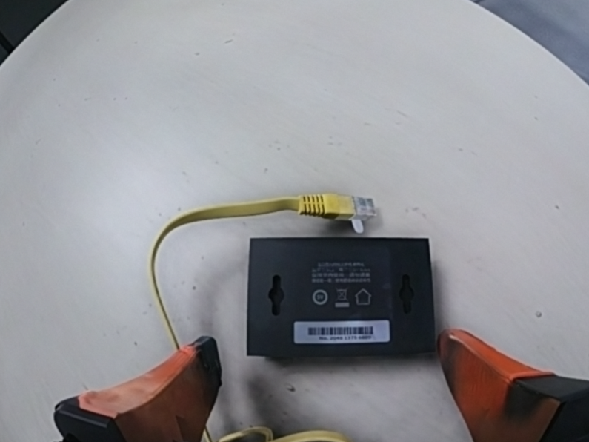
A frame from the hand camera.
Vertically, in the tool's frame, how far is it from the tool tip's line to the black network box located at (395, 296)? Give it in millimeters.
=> 20 up
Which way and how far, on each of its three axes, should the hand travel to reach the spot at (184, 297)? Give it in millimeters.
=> 79 left / 10 up / 33 forward
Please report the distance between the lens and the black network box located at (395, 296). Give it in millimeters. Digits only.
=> 129
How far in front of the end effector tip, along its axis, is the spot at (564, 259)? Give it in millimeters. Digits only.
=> 44
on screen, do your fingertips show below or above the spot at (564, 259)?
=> below
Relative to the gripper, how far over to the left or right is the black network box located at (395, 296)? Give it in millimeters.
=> 27 right
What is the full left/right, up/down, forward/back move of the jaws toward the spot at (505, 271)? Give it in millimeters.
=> 102 right / 20 up / 40 forward
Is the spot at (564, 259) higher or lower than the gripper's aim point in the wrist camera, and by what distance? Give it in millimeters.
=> 27 up
